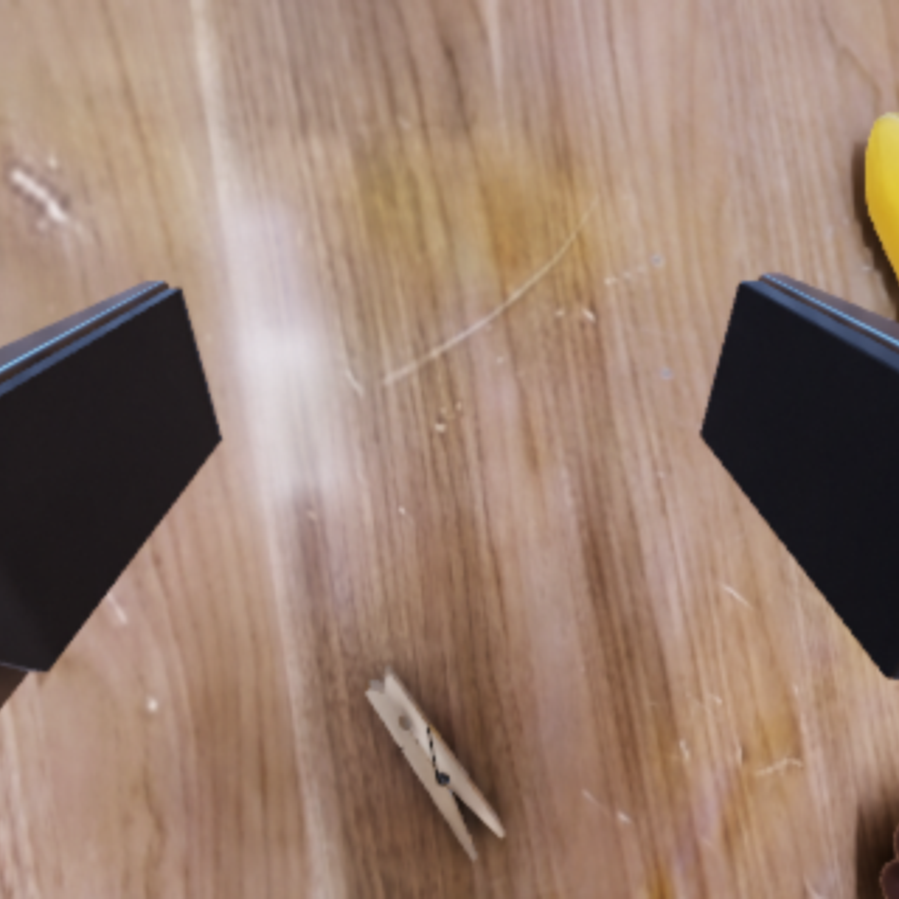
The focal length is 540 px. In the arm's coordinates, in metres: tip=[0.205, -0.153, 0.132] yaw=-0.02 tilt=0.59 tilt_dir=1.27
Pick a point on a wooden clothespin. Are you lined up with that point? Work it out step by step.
Wooden clothespin: at (442, 768)
Where the gripper would land: (406, 417)
Error right in the image ≈ 0.012 m
Error up in the image ≈ -0.124 m
Image right, in the arm's axes = (cos(yaw), sin(yaw)) = (cos(-0.02), sin(-0.02)) = (1.000, -0.020)
Image up, in the arm's axes = (-sin(yaw), cos(yaw)) = (0.020, 1.000)
Move = error right × image right + error up × image up = 0.012 × (1.000, -0.020) + (-0.124) × (0.020, 1.000) = (0.010, -0.124) m
Goal = tip + move = (0.205, -0.153) + (0.010, -0.124) = (0.215, -0.277) m
Distance to move = √(0.010² + (-0.124)²) = 0.124 m
Lined up (within 0.02 m)? 0.124 ≥ 0.02, so no
